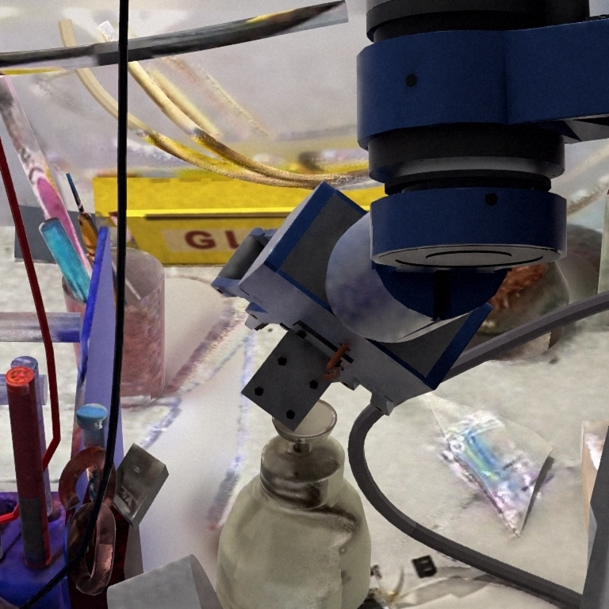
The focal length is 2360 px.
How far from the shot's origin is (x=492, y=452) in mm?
1227

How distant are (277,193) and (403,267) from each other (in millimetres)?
608

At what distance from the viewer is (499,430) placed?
1243 millimetres

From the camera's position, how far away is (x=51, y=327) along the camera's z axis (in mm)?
1099

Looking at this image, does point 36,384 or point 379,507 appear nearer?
point 36,384

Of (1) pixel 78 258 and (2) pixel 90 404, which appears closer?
(2) pixel 90 404

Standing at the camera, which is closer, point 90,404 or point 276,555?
point 90,404

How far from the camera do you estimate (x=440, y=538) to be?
3.813 ft

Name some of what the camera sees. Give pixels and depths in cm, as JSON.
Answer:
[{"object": "small packet", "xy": [501, 453], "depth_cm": 122.6}, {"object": "cable", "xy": [353, 453], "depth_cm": 111.3}]

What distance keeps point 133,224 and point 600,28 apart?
2.217 ft

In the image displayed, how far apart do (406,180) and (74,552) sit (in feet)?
1.135

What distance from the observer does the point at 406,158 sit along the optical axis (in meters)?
0.729

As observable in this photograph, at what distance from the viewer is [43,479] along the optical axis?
1.018m

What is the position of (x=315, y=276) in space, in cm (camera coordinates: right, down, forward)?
(0.4, -1.1, 89.0)

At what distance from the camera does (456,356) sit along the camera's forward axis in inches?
35.25

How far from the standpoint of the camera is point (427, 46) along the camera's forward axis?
72.5 cm

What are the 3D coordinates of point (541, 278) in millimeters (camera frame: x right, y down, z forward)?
(130, -14, 1294)

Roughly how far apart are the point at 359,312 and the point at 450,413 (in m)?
0.433
